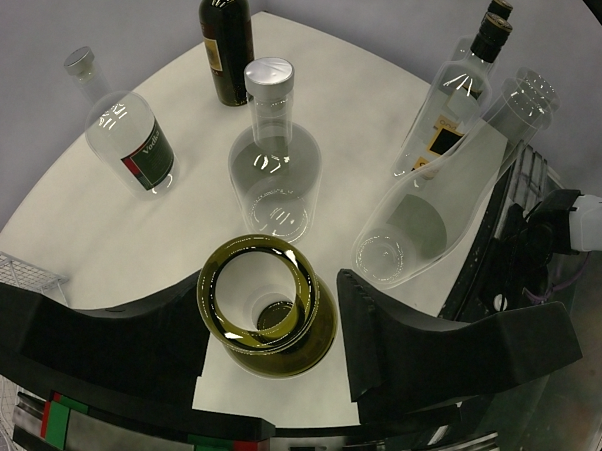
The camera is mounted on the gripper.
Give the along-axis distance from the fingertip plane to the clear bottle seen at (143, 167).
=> I'd say 18.7 cm.
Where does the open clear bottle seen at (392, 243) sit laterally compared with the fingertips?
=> 8.9 cm right or so.
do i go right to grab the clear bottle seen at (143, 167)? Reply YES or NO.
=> NO.
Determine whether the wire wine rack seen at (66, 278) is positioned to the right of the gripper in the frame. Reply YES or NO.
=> NO.
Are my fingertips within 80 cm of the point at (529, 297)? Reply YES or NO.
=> YES.
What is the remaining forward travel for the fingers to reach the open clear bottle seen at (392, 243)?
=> 6.0 cm ahead.
